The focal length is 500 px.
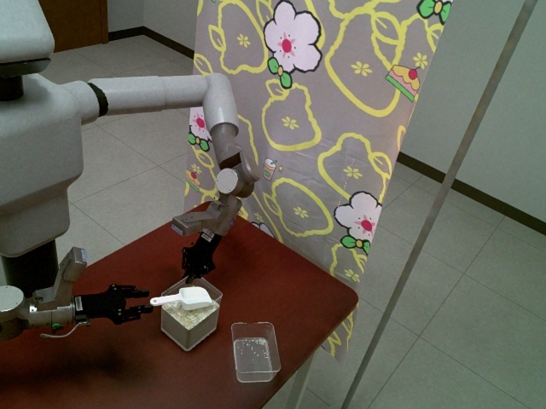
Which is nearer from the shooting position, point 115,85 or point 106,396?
point 106,396

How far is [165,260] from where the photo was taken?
4.610 ft

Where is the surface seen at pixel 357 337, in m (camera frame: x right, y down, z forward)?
(0.385, 0.606, 2.248)

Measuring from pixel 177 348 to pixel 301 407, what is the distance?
93.4cm

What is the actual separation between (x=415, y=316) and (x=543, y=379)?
606mm

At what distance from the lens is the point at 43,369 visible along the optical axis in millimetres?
1083

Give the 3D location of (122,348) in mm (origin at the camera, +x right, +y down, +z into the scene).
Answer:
(-352, 336, 1158)

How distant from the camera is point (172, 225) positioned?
1060 millimetres

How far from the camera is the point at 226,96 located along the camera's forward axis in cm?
127.8

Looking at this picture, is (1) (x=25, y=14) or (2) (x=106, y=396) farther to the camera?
(2) (x=106, y=396)

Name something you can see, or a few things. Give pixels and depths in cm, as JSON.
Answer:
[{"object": "small clear container", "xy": [257, 348], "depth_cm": 121.8}, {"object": "white plastic scoop", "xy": [200, 297], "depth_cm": 118.7}]

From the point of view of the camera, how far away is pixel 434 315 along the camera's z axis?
2.44 metres

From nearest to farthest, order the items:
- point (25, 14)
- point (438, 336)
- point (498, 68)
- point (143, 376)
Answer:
point (25, 14), point (498, 68), point (143, 376), point (438, 336)

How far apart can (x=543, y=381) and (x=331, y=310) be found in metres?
1.46

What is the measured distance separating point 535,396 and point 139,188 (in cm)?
223.3

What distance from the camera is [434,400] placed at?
2.05 metres

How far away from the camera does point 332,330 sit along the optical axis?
130.4 cm

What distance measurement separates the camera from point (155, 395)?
3.535 ft
